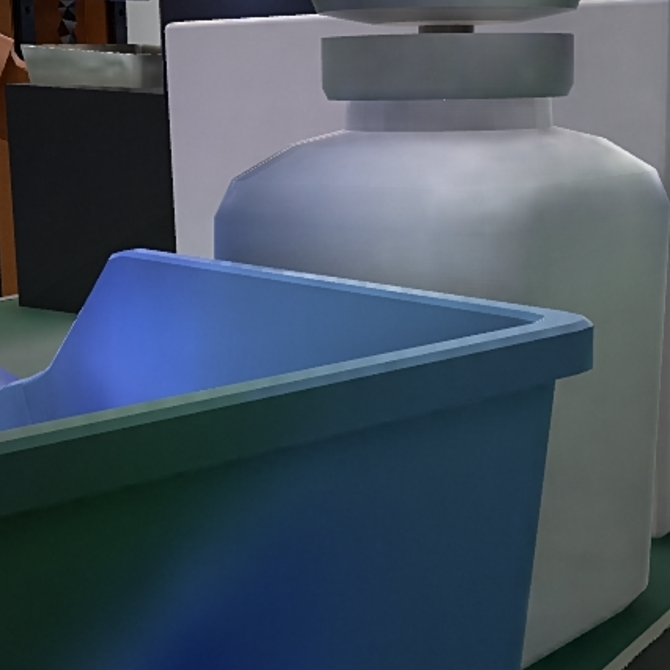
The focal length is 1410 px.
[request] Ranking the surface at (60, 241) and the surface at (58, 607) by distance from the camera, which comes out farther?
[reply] the surface at (60, 241)
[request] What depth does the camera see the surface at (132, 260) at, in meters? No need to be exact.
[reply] 0.24 meters
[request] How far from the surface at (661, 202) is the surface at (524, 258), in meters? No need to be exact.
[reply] 0.04 meters
